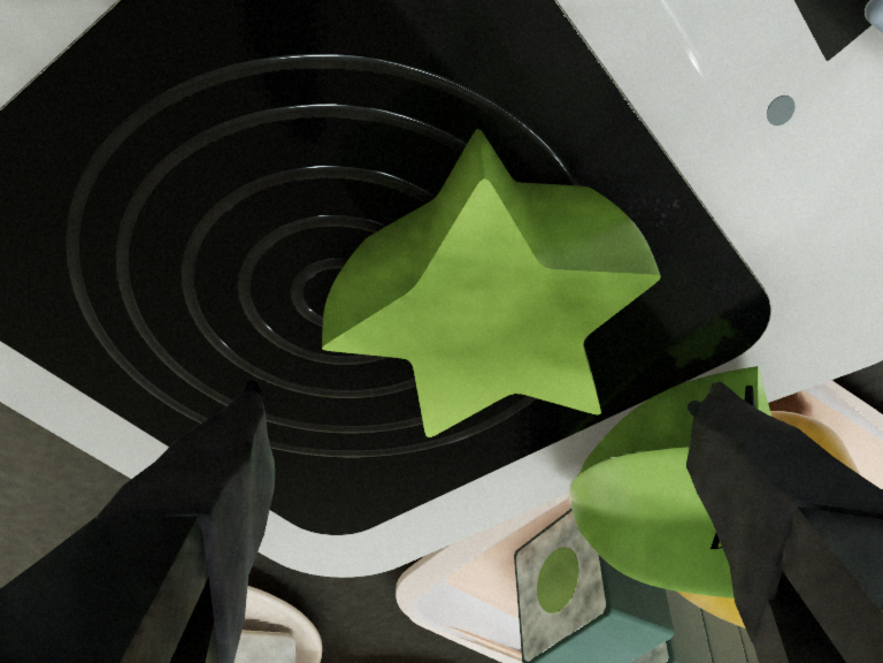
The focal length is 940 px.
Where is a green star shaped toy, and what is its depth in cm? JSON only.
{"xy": [446, 286], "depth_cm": 12.3}
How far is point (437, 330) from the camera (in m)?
0.129
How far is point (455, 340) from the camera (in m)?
0.130
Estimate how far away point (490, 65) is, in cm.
13.0
